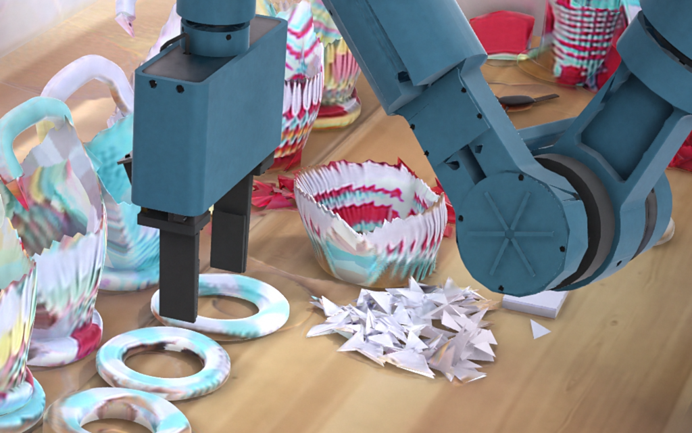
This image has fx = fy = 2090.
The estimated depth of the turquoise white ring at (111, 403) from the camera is 1.37 metres.
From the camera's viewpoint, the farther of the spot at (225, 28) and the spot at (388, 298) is the spot at (388, 298).
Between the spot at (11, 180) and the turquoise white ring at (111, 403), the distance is 0.17 metres.
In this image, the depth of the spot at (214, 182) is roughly 1.25 metres.
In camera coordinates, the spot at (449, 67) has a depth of 1.18 metres.
